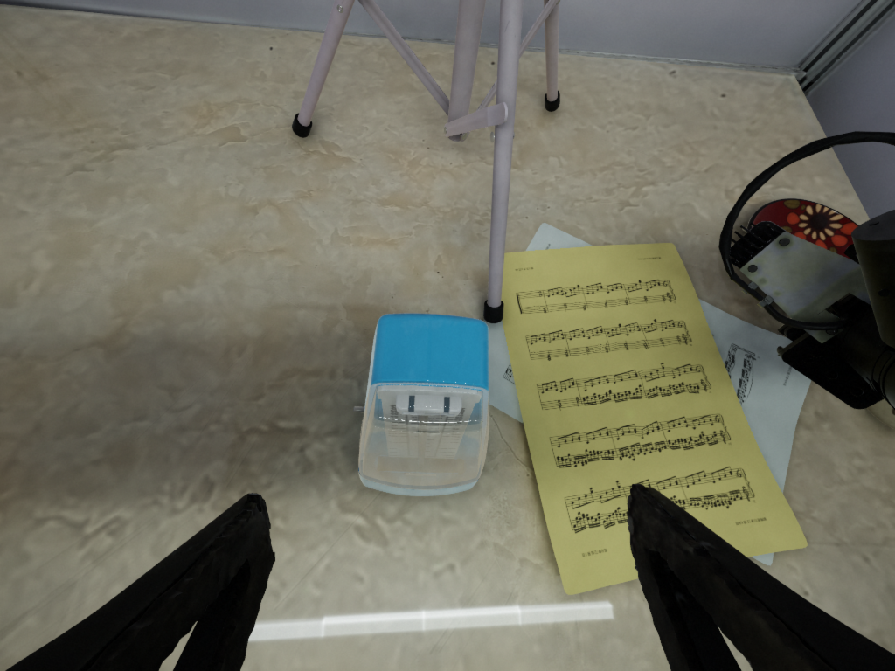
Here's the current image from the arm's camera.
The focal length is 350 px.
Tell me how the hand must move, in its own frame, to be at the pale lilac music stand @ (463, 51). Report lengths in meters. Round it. 0.01 m right, 0.15 m up and 0.28 m forward, gripper frame.
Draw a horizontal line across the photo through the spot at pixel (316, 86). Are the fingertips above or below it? In the photo, the fingertips are below the spot at pixel (316, 86).
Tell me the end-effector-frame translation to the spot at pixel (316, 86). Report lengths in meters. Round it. The spot at pixel (316, 86) is 0.13 m left, 0.14 m up and 0.35 m forward.
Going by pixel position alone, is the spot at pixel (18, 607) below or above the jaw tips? The spot at pixel (18, 607) appears below the jaw tips in the camera image.
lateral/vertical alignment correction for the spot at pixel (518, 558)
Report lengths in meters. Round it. The move is 0.05 m right and 0.20 m down.
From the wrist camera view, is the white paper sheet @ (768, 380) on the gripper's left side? no
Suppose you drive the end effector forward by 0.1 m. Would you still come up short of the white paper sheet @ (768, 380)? yes
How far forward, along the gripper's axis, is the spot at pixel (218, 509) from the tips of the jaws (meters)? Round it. Approximately 0.11 m.
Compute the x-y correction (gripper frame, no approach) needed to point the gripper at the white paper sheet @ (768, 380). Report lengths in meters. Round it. In the tool frame, pointing the fingers straight at the white paper sheet @ (768, 380) calls for a shift of 0.31 m right and 0.11 m down.
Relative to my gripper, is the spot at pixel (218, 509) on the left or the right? Should be left.
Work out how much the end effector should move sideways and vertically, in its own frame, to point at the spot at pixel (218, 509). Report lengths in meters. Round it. The sideways and vertical offset from the gripper's axis to the spot at pixel (218, 509) is 0.18 m left and 0.16 m down.
